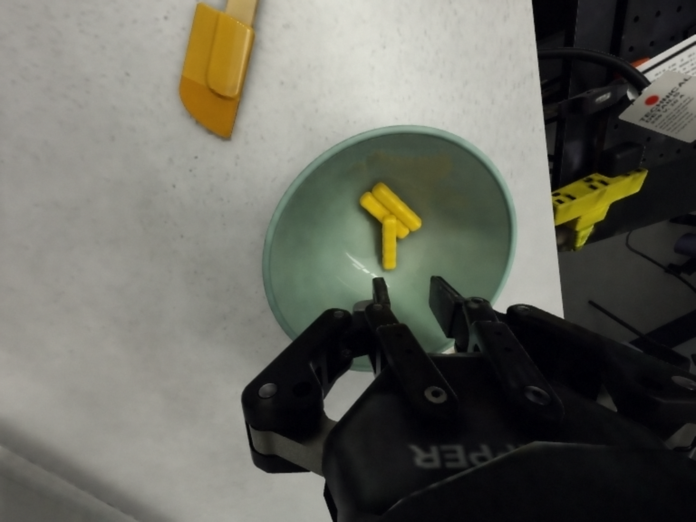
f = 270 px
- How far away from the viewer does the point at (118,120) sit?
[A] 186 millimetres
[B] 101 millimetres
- [A]
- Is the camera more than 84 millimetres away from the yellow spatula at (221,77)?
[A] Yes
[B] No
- [A]
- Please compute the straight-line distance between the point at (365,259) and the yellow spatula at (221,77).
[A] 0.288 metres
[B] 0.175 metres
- [B]
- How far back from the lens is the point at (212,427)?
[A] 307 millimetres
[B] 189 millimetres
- [A]
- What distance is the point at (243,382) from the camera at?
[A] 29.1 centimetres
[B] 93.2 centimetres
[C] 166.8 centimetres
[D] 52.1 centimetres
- [A]
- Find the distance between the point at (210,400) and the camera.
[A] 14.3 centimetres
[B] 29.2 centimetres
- [B]
